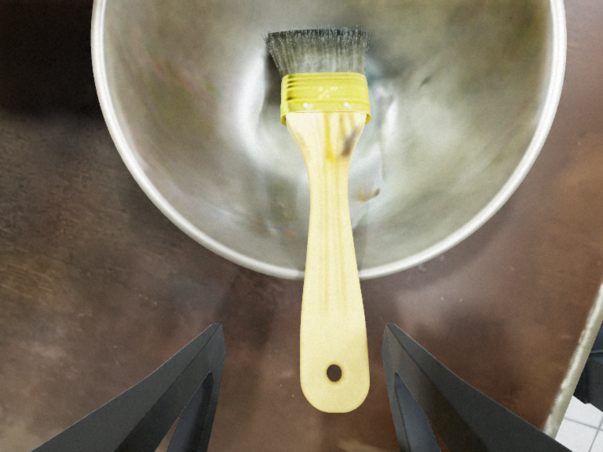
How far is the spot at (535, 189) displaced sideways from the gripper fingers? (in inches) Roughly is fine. right by 6
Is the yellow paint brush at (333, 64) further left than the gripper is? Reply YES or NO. NO
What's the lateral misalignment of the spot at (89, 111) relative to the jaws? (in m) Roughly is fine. left by 0.13
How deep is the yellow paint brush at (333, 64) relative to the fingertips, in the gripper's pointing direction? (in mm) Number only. 102
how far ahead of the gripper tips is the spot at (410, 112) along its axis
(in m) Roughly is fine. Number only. 0.11
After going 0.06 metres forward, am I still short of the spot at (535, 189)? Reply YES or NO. YES
